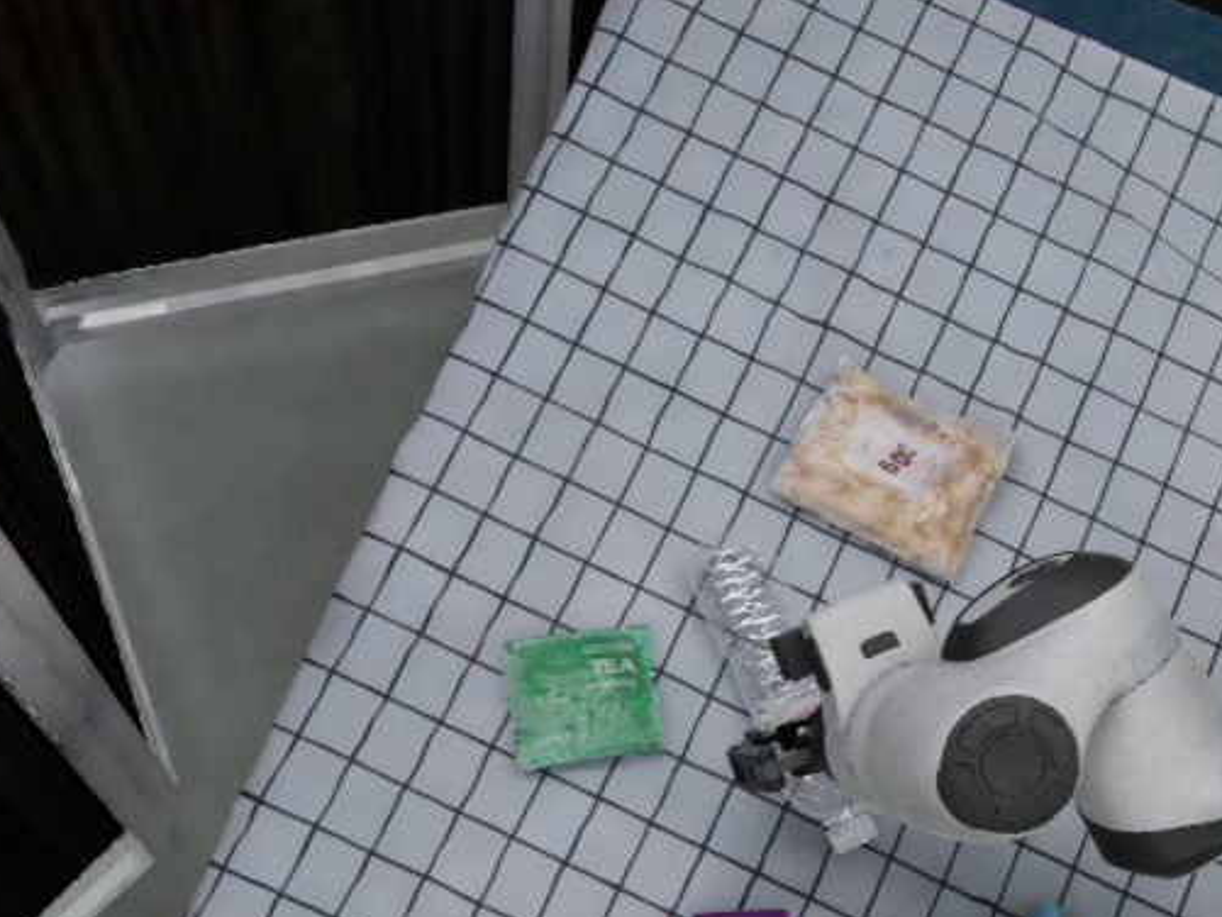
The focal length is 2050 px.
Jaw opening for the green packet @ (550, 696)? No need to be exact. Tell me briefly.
Something like 0.1 m.
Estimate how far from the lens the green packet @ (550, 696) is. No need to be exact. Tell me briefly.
1.4 m from the camera.
